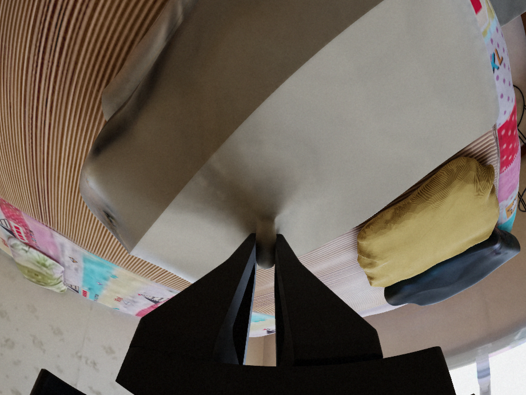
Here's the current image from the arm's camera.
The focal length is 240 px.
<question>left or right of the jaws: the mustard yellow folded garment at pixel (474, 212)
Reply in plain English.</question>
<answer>Should be right.</answer>
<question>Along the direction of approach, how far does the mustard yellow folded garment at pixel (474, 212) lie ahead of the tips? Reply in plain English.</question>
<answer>11.0 centimeters in the pointing direction.</answer>
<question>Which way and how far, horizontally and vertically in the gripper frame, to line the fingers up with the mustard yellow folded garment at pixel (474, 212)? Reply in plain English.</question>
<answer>You'd move 27.4 centimeters right and 5.0 centimeters down.</answer>
